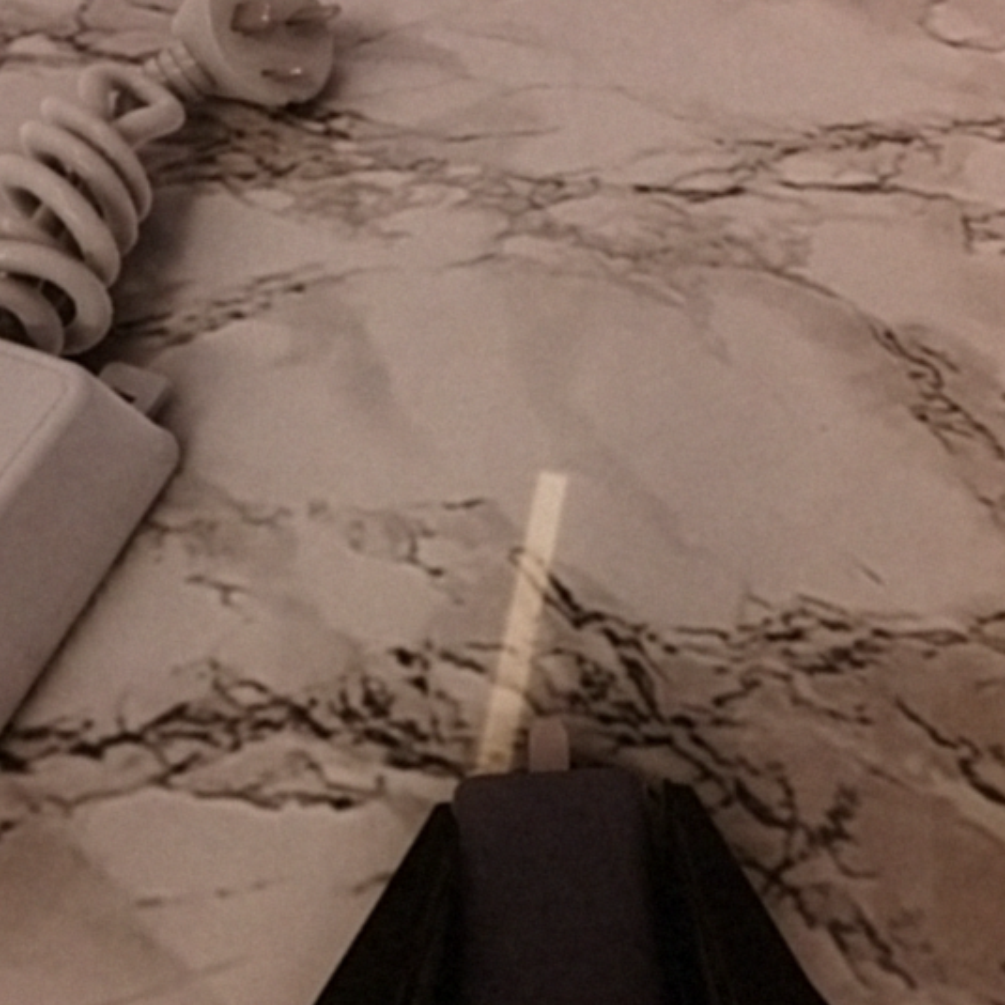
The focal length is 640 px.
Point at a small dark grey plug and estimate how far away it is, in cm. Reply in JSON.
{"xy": [590, 947], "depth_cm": 7.0}
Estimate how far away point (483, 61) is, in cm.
19.7
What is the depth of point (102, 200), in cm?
14.3
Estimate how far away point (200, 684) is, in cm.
12.2
